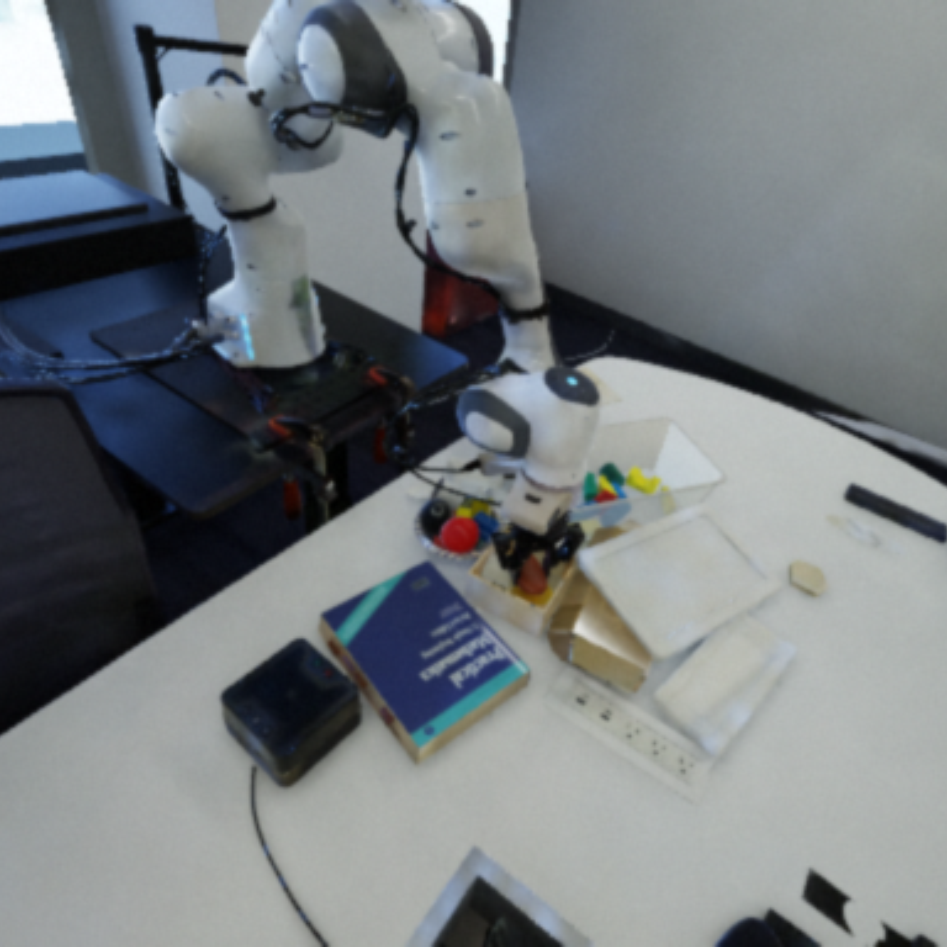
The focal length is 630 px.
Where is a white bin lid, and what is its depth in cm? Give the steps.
Position in the image: (672, 602)
Edges: (648, 523), (714, 631)
Size in pixels = sqrt((714 - 648)**2 + (631 - 523)**2) = 127 px
Physical size ~ 20.8 cm
Distance = focal length * physical size / size in pixels = 630 * 20.8 / 127 = 103.2 cm
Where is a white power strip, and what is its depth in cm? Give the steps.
Position in the image: (590, 701)
Edges: (553, 680), (707, 782)
Size in pixels = sqrt((707 - 553)**2 + (782 - 680)**2) = 185 px
Physical size ~ 23.6 cm
Distance = focal length * physical size / size in pixels = 630 * 23.6 / 185 = 80.4 cm
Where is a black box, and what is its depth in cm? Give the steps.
Position in the image: (267, 706)
Edges: (255, 668), (330, 750)
Size in pixels = sqrt((330 - 255)**2 + (750 - 668)**2) = 111 px
Physical size ~ 13.4 cm
Distance = focal length * physical size / size in pixels = 630 * 13.4 / 111 = 76.1 cm
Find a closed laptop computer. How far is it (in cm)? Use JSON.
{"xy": [67, 208], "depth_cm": 123.0}
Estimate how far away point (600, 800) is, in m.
0.776
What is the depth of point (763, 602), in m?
1.071
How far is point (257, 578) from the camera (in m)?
0.952
